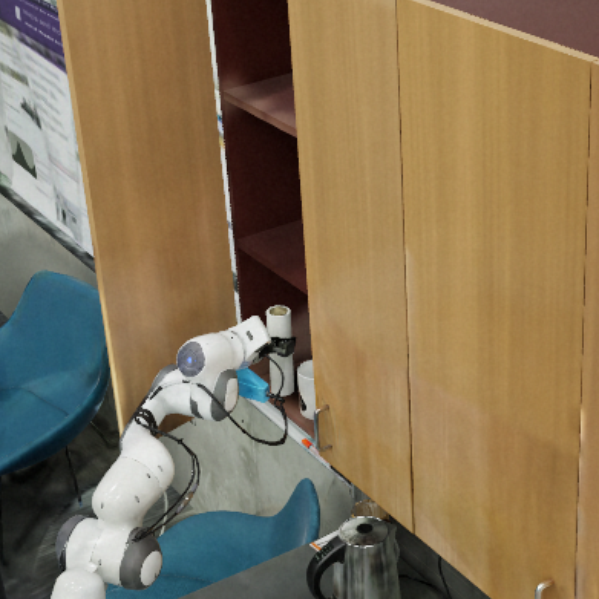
Which one is closer to the lens, the cabinet door at 524,346 or the silver electric kettle at 377,584, in this image?
cabinet door
What margin of depth does the surface at 152,365 have over the surface at 501,596? Report lengths in feet. Digits only.
1.6
Tell me the distance from the viewpoint to the surface at 207,438. Report lengths in feet. Digits only.
16.0
need distance the silver electric kettle at 377,584 to the cabinet door at 524,346
Report lengths in feet. Digits only.
3.7
Am I right that the surface at 379,189 is closer to the camera than the surface at 255,22, or not?
yes
Give the depth of the surface at 471,137 relative to the camera. Report lengths in feet. Digits only.
7.3
Depth to the surface at 472,348, please. Report lengths in feet. Digits only.
7.9
